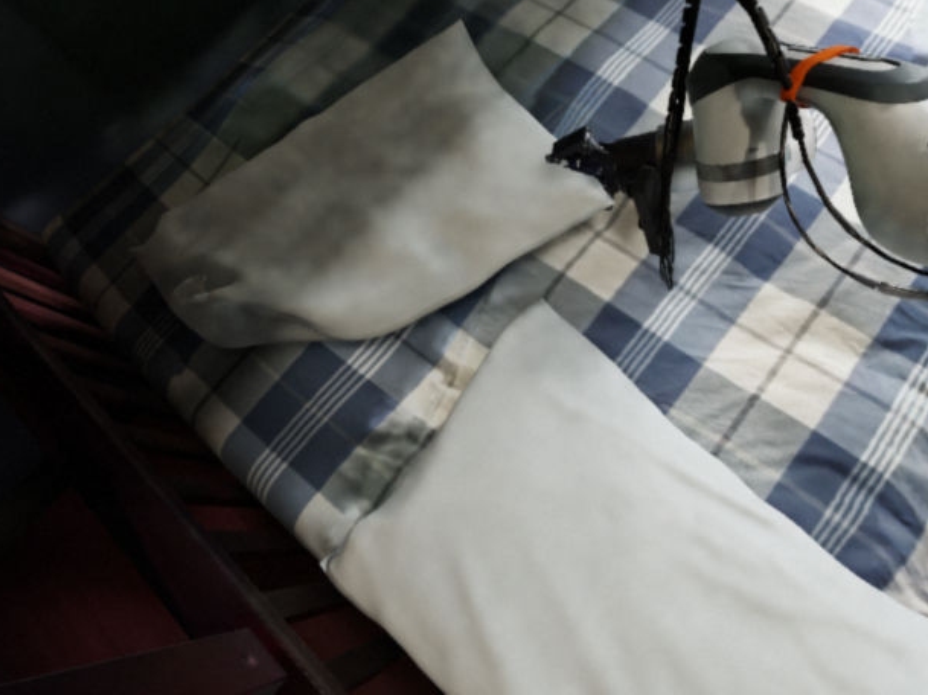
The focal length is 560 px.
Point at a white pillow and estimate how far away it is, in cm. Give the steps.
Location: (346, 235)
Opposite edges: (196, 333), (531, 114)
Size in the image = √((531 - 196)² + (333 - 114)²) = 400 px
True size ≈ 56.0 cm
Distance = focal length × true size / size in the image = 560 × 56.0 / 400 = 78.4 cm
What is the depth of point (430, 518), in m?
0.61
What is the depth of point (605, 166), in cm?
73.6
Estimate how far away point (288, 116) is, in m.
0.96
